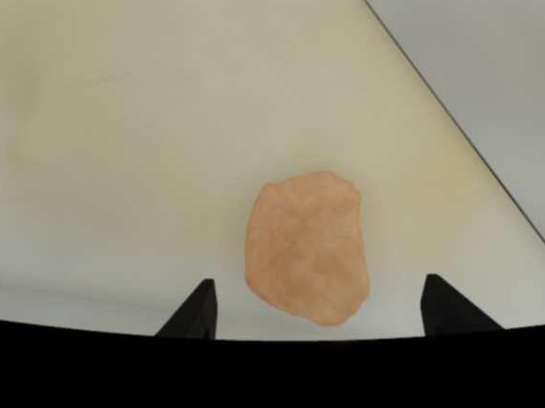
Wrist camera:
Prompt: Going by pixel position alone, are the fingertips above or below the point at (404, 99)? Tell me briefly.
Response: The fingertips appear below the point at (404, 99) in the 2D image.

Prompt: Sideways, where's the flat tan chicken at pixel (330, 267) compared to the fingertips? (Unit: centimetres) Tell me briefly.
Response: 0.4 cm right, roughly.

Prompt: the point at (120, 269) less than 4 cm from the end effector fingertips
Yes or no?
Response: no

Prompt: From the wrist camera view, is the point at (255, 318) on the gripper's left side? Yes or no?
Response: yes

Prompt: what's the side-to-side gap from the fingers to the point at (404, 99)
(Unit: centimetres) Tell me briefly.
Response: About 3.1 cm right, I think.

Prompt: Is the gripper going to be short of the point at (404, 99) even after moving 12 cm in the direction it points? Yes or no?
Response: no

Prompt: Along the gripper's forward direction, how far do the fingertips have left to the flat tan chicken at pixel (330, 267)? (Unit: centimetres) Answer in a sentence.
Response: It's 0.9 cm.

